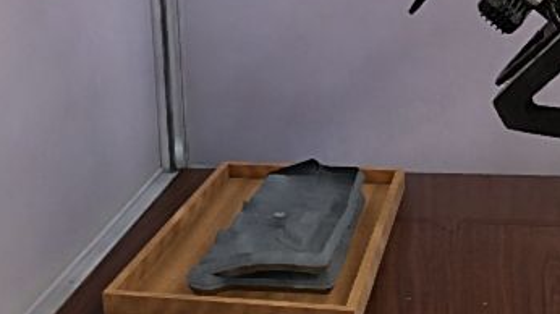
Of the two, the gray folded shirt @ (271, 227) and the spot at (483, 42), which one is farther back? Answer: The spot at (483, 42).
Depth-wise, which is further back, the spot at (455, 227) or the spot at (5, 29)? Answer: The spot at (455, 227).
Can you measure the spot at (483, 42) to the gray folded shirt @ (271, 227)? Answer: 40.4 centimeters.
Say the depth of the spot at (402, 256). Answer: 96.5 centimeters.
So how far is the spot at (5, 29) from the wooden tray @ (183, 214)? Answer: 27.1 centimeters.
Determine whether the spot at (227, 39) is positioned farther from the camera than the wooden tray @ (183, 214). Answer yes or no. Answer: Yes.
